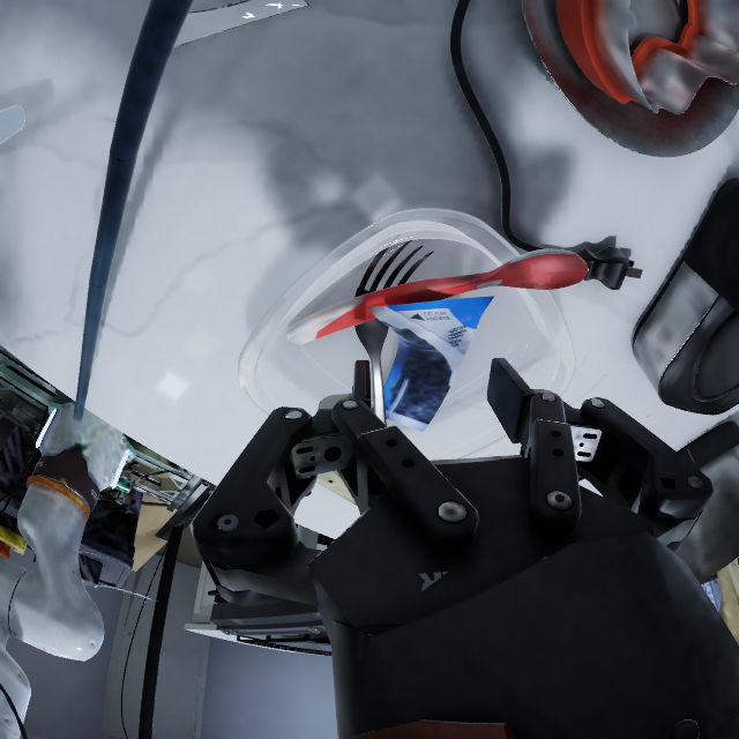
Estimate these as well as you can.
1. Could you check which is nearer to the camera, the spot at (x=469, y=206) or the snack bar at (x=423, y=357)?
the spot at (x=469, y=206)
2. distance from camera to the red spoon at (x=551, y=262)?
138 millimetres
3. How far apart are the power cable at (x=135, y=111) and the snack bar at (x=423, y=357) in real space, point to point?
181 millimetres
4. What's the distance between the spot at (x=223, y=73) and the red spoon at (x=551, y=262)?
165 millimetres
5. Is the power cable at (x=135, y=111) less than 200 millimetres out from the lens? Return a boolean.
true
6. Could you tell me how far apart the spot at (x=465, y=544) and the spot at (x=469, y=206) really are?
160 millimetres
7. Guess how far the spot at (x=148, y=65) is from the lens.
52 millimetres
